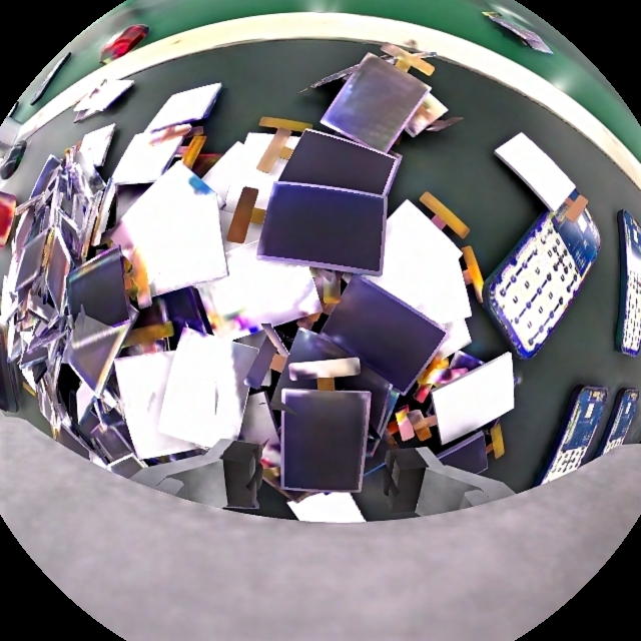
From the lens, the circuit board seen at [536, 277] is about 3.8 inches away.
Relative to the camera, the loose screen seen at [328, 451] sits at a depth of 3.7 inches.
The picture puts point [258, 261] at a depth of 3.8 inches.
Point [255, 275] has a depth from the camera of 3.8 inches.
Point [463, 142] appears at a camera distance of 4.0 inches.
Straight-line distance, the circuit board seen at [536, 277] to the loose screen seen at [328, 451]: 5.0 inches.
Point [352, 163] appears at a camera distance of 3.9 inches.
Seen from the camera, point [253, 160] lies at a depth of 4.0 inches.
